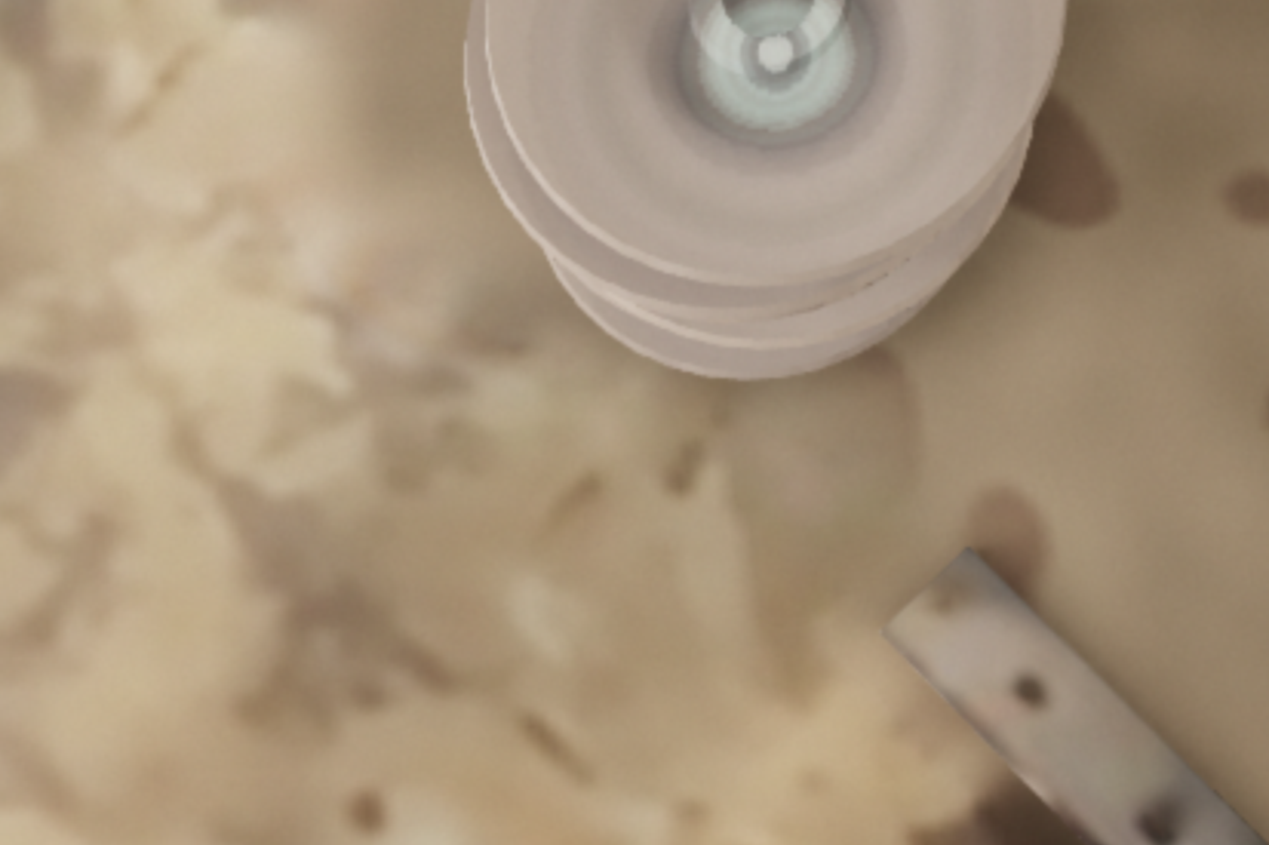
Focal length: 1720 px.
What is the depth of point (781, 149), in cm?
29.4
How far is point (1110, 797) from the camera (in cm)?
34.8
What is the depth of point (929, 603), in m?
0.358
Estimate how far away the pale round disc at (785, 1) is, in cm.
29.6
